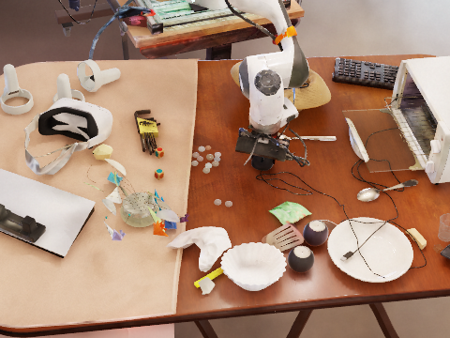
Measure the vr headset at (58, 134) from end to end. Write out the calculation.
Physical size ≈ 25.4 cm
Edges: (25, 157), (100, 107)
Size in pixels = √((100 − 25)² + (157 − 107)²) = 90 px
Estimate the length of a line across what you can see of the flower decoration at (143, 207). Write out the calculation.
Physical size ≈ 10.4 cm
Edges: (136, 227), (150, 192)
Size in pixels = √((150 − 136)² + (227 − 192)²) = 38 px
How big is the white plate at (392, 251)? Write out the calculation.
Physical size ≈ 22.0 cm
Edges: (328, 250), (412, 250)
Size in pixels = 412 − 328 = 84 px
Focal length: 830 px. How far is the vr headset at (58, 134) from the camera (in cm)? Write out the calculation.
Depth = focal length × physical size / size in pixels = 830 × 25.4 / 90 = 234.2 cm
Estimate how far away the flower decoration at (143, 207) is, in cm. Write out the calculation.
Depth = focal length × physical size / size in pixels = 830 × 10.4 / 38 = 227.2 cm
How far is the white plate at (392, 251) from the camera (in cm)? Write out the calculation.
Depth = focal length × physical size / size in pixels = 830 × 22.0 / 84 = 217.4 cm
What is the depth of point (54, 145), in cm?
233.9
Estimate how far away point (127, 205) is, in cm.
212.0
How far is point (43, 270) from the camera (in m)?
2.008
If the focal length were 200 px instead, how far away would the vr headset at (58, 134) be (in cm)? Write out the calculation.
Depth = focal length × physical size / size in pixels = 200 × 25.4 / 90 = 56.4 cm
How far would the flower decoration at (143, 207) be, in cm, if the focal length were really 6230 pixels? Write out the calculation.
Depth = focal length × physical size / size in pixels = 6230 × 10.4 / 38 = 1705.1 cm
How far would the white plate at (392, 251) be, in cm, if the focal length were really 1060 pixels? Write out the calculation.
Depth = focal length × physical size / size in pixels = 1060 × 22.0 / 84 = 277.6 cm
